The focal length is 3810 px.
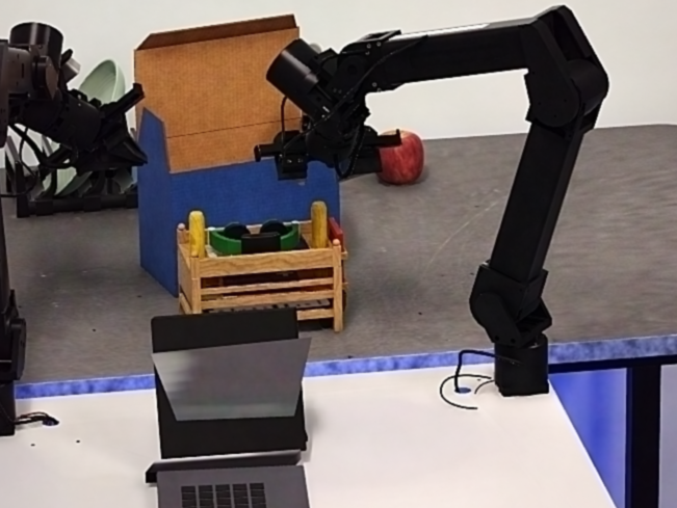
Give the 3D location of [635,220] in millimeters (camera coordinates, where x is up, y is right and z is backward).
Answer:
(42, 378, -4845)

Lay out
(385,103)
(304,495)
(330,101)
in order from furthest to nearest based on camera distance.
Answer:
(385,103) > (330,101) > (304,495)

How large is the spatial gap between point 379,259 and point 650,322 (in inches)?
15.44

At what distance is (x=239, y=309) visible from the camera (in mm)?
4493

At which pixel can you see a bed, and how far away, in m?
(188, 290), 4.468 m

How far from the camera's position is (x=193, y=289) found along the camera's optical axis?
444.1 cm

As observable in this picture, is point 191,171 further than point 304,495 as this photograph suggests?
Yes

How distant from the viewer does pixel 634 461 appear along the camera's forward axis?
5.259 m

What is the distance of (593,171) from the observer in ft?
16.488

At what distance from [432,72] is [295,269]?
14.33 inches

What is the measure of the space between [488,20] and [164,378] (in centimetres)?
116.2

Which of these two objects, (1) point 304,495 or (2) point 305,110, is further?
(2) point 305,110

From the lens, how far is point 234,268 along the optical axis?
14.578 ft

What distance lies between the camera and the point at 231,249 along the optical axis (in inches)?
176.05

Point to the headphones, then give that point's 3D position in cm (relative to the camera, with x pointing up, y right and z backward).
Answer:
[277, 238], at (1.8, -7.2, -446.5)

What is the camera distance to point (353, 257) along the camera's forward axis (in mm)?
4735

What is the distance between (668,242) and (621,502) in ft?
2.408

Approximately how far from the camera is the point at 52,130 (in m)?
4.388

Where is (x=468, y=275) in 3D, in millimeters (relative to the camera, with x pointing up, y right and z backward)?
(-27, 159, -4667)
